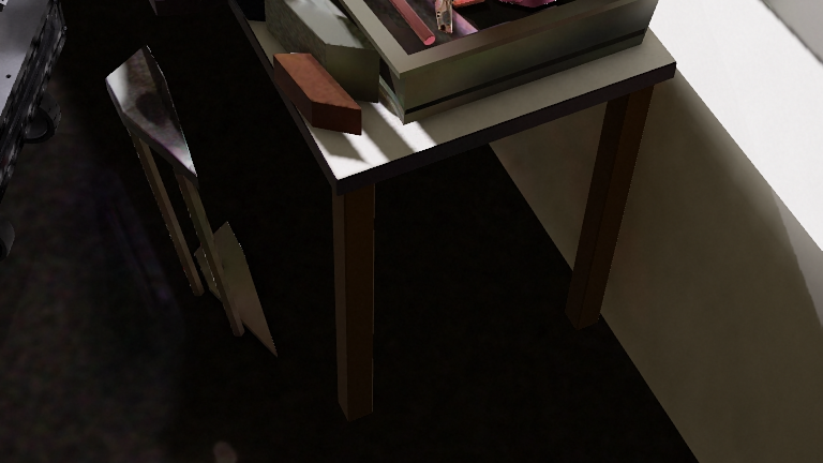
the red brown block real-world length (meters): 0.16
the red brown block range from camera (meters): 2.01
